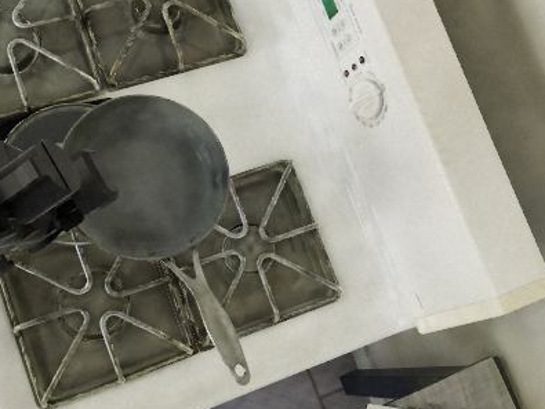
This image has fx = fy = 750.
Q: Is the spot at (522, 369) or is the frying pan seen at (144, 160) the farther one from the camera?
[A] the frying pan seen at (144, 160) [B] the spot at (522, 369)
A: B
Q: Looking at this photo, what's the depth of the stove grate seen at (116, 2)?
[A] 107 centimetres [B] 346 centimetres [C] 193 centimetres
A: A
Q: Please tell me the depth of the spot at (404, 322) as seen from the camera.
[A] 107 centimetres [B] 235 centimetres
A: A
